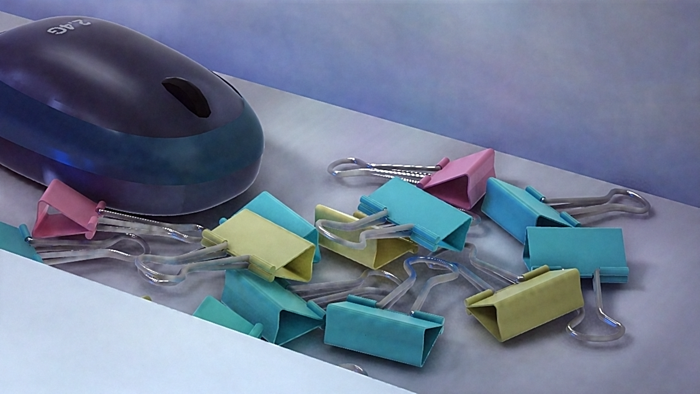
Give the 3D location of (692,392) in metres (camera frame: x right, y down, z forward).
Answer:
(0.082, 0.047, 0.506)

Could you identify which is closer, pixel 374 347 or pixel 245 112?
pixel 374 347

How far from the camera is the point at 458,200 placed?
0.584 meters

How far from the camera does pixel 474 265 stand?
0.550 metres

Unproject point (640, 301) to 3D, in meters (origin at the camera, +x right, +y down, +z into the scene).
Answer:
(0.075, 0.027, 0.545)

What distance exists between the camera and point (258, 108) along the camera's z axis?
644 millimetres

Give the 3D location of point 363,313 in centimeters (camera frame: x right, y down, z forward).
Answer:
(0.3, 2.8, 50.9)

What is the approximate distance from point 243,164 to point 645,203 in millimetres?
113

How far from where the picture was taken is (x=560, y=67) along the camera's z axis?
1.979 ft

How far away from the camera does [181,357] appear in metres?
0.395

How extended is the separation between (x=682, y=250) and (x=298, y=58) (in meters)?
0.143

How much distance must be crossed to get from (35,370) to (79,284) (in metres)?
0.034

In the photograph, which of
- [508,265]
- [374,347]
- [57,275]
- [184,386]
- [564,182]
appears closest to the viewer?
[184,386]

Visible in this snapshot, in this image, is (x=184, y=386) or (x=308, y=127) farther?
(x=308, y=127)

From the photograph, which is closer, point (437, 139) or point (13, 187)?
point (13, 187)

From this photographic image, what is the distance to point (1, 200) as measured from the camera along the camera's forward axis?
1.908 ft

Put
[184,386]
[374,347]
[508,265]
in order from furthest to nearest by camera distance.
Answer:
[508,265], [374,347], [184,386]

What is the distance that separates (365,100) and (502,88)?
48 millimetres

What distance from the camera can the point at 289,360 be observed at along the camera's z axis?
1.299 feet

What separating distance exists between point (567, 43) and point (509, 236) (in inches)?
2.45

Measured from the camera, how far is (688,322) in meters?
0.536

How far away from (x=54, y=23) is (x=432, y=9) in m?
0.110

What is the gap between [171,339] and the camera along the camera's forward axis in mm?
400
